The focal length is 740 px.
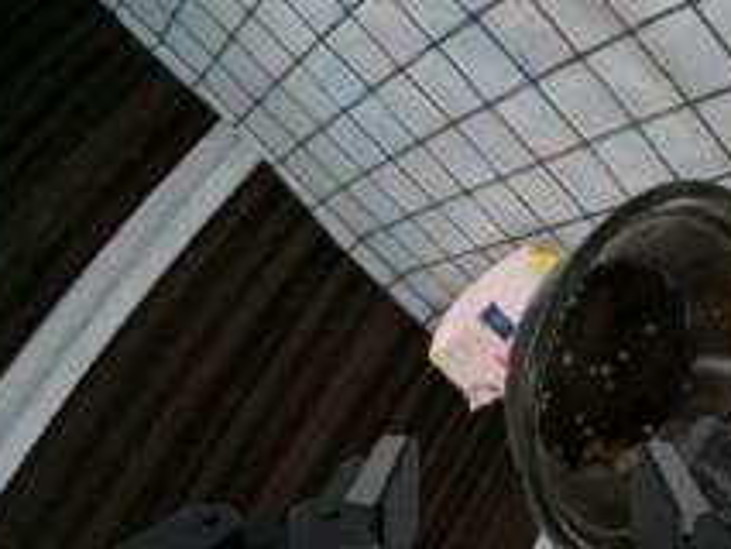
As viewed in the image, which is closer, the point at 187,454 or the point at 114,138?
the point at 187,454

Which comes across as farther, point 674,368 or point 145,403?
point 145,403

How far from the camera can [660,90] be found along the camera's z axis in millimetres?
335

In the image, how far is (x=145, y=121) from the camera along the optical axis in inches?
27.22

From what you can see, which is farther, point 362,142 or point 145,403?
point 145,403

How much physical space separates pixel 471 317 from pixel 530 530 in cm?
34.5

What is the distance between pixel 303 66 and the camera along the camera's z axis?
0.49 m

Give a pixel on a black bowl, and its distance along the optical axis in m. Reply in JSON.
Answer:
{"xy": [670, 337], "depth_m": 0.258}

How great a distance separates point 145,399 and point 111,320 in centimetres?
7.2

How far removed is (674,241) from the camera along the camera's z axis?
234mm

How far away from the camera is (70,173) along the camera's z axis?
66.2cm

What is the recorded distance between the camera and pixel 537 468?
19.3 cm

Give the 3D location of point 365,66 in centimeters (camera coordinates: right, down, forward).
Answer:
(-0.3, -13.0, 45.7)

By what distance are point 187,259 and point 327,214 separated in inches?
5.53

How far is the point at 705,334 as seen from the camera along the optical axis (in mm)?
256

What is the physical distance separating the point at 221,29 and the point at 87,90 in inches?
10.26

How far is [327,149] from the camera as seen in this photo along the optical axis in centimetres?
55.5

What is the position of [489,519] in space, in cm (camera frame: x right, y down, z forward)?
(12.0, 25.3, 72.7)
